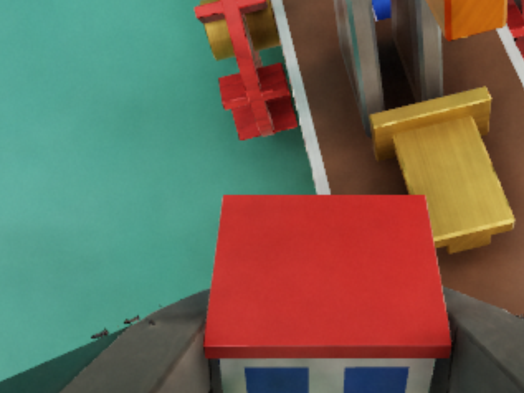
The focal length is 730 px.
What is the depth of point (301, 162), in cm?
23.5
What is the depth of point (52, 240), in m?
0.234
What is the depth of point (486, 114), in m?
0.159
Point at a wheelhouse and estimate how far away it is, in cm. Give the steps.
Position in the image: (313, 304)
Edges: (206, 323), (447, 323)
Span in pixels = 447 − 206 = 241 px
Real span ≈ 3.3 cm
Distance from the camera = focal length × real span ÷ span in pixels = 730 × 3.3 ÷ 241 = 10.0 cm
